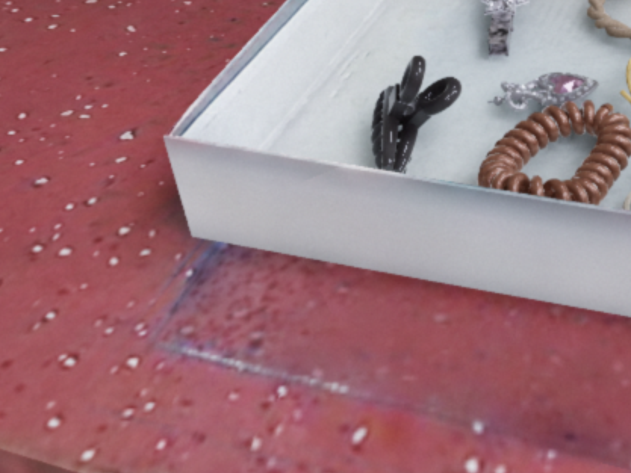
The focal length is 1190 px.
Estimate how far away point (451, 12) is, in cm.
47.4
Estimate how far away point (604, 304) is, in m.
0.326
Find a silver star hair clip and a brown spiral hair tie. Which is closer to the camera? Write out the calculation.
Silver star hair clip: pixel (500, 18), depth ≈ 44.9 cm
Brown spiral hair tie: pixel (615, 153), depth ≈ 36.5 cm
Comparison: 36.5 < 44.9
Closer: brown spiral hair tie
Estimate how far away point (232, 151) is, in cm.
34.5
